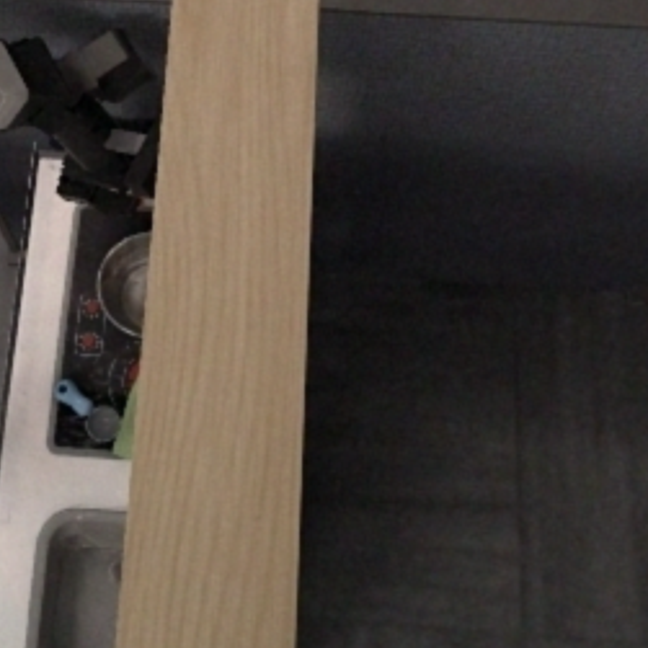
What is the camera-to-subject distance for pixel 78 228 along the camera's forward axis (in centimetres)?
126.7

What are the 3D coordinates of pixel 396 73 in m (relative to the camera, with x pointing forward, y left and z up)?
(1.237, -0.078, 0.268)

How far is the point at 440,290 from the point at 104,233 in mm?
823

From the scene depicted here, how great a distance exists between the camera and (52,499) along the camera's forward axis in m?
1.196

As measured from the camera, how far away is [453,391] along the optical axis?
1.925 m

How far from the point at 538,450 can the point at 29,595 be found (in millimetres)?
976

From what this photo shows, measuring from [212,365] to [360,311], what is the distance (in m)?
1.151

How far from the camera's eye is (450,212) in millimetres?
1647

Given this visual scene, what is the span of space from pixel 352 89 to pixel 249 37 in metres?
0.418

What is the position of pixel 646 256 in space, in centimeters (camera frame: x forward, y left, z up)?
(180.4, -48.1, 10.4)

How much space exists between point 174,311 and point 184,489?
0.401 feet

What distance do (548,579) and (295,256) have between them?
1179 mm

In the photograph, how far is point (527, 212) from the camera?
163.8 centimetres

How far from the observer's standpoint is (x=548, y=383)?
6.375 ft

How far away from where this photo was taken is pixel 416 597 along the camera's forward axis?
6.036 feet

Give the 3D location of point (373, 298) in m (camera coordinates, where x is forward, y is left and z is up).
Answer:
(1.952, -0.080, 0.044)

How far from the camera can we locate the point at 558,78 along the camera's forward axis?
1.242 metres

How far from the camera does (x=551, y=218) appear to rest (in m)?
1.655
